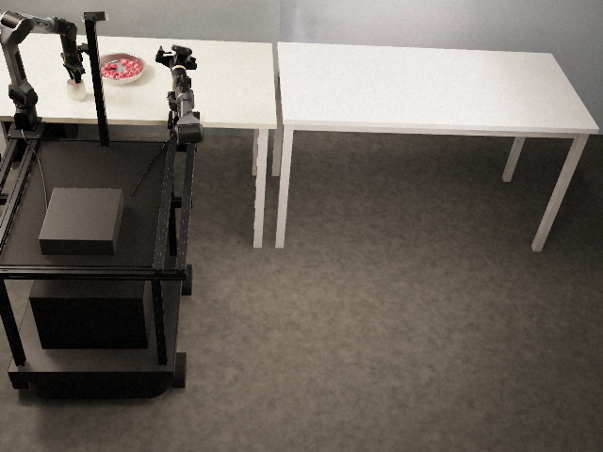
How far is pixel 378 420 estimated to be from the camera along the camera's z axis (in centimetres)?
281.5

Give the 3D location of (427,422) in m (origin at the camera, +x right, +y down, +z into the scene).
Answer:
(0.491, 0.767, 2.826)

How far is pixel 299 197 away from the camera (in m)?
3.789

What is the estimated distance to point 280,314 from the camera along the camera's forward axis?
10.438ft

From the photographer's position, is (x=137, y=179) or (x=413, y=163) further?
(x=413, y=163)

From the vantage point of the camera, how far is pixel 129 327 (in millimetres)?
2592

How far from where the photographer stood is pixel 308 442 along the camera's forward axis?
272.1cm

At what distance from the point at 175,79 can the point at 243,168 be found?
1.307m

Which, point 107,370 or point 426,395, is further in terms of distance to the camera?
point 426,395

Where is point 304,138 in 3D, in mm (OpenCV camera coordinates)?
(19, -504, 4187)

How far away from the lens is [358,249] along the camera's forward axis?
3530mm

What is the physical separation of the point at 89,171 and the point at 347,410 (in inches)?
52.88

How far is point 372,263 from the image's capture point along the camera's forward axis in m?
3.464

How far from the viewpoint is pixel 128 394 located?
8.944 feet

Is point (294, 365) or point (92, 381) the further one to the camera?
point (294, 365)

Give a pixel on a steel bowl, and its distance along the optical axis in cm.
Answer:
(113,58), 320.3 cm

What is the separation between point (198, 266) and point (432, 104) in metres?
1.288

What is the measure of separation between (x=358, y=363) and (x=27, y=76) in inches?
72.66

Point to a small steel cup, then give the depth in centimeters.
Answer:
(72,90), 292.3 centimeters
